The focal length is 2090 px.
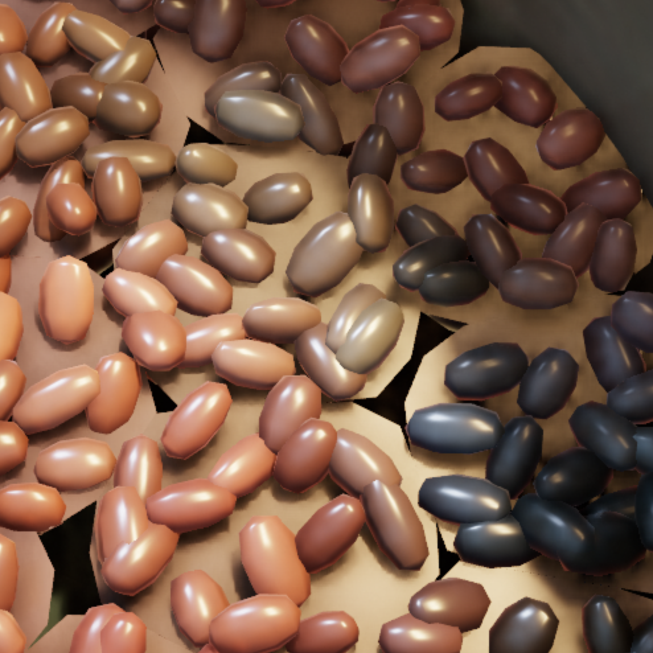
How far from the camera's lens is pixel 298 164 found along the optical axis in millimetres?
277

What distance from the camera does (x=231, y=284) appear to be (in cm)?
27.0

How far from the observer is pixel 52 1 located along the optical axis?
0.29 meters

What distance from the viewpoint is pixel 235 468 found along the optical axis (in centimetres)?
25.4

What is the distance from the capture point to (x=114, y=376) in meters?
0.26

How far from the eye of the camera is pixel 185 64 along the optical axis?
28.4 cm

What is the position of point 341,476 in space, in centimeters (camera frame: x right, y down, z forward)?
(0.2, 1.8, 25.4)

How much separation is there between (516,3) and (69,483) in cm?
8.7

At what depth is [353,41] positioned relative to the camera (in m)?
0.28

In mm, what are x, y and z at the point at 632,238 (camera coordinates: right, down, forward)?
(39, -11, 266)

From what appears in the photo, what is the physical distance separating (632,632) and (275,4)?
98 millimetres

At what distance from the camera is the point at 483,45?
293 mm

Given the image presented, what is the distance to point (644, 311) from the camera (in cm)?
26.0

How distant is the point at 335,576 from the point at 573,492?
1.20 inches

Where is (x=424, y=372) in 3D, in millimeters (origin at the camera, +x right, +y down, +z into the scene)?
(12, 6, 264)
